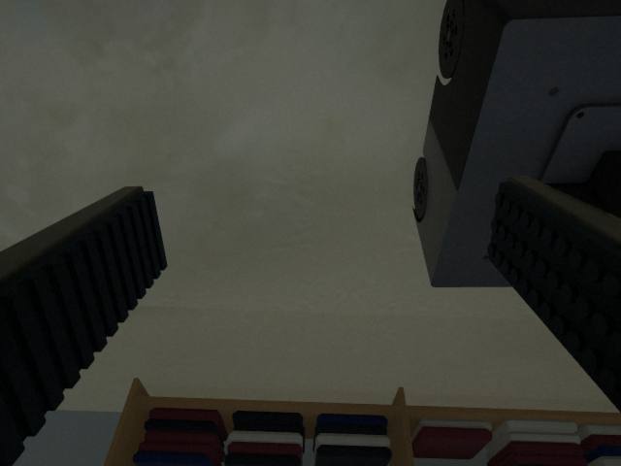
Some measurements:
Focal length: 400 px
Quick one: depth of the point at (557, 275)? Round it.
0.06 m.
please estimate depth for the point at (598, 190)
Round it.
0.58 m.
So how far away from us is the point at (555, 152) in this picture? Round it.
0.57 m.
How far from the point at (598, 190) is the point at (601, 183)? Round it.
0.01 m.
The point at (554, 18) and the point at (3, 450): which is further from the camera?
The point at (554, 18).
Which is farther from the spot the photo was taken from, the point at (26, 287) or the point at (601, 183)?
The point at (601, 183).
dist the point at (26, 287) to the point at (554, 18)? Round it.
0.57 m.
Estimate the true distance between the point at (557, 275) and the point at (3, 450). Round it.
0.08 m.
